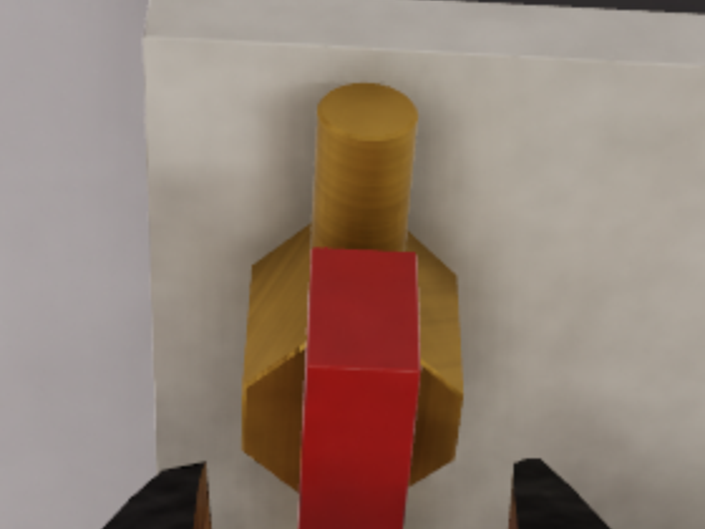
What is the depth value of the point at column 535, row 308 (cm)? 15
Guess how far the point at column 89, row 122 is from the lens. (Unit: cm) 20
The point at column 504, row 285 vs the point at column 21, row 454: is the first one nearer the camera? Yes or no? Yes.
What's the camera depth reading for the point at column 245, row 187 (cm)? 15
